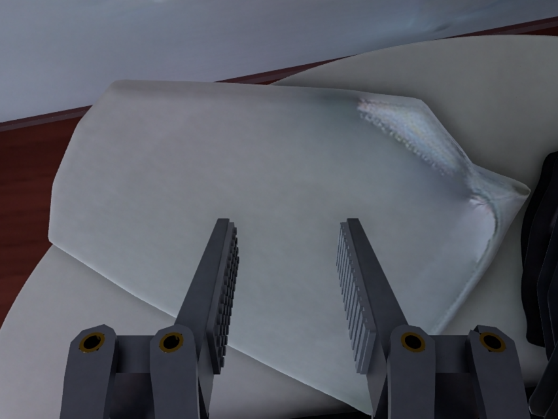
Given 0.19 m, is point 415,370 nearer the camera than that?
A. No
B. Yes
B.
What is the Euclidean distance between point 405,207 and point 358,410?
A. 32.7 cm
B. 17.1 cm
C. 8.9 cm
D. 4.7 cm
B.
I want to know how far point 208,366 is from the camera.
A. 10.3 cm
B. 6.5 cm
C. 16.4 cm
A.
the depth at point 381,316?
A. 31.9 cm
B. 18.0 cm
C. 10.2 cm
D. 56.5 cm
C.
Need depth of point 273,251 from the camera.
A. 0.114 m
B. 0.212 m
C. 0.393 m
B.
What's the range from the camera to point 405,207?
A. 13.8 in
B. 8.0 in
B.
